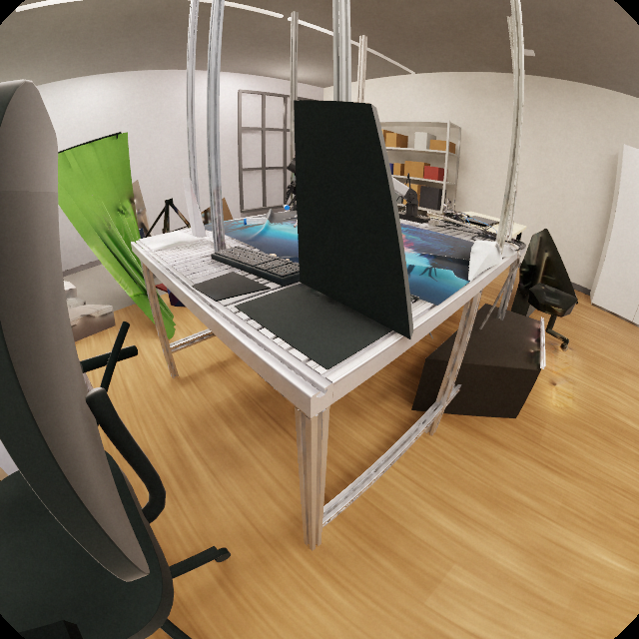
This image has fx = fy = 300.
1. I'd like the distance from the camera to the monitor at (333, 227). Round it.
About 0.51 metres
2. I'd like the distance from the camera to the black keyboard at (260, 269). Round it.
About 0.70 metres
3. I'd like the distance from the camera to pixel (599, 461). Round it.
About 0.88 metres
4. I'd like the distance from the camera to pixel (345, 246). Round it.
About 0.51 metres
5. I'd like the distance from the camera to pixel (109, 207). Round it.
About 2.02 metres
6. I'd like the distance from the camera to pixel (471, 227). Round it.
About 1.27 metres
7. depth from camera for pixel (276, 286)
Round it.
About 0.66 metres
